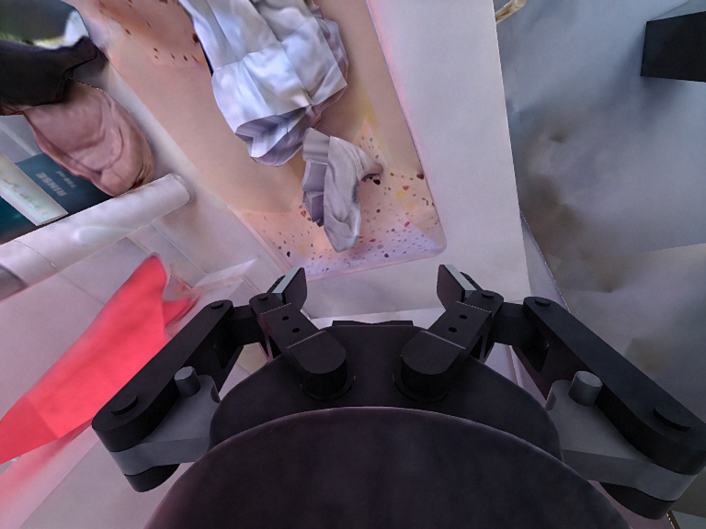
depth reading for the lavender cloth at column 322, row 177 = 34.1 cm
proximity winner the spot at column 500, row 338 vs the dusty pink cloth at column 121, row 158 = the spot at column 500, row 338
the dusty pink cloth at column 121, row 158 to the lavender cloth at column 322, row 177 straight line = 26.5 cm
distance between the spot at column 131, row 35 and the spot at column 74, row 35 = 6.7 cm
viewer distance to the spot at column 74, row 35 = 25.5 cm
the spot at column 517, row 336 or the spot at column 166, row 341 in front = the spot at column 517, row 336
the spot at column 99, row 373 range from camera = 30.3 cm
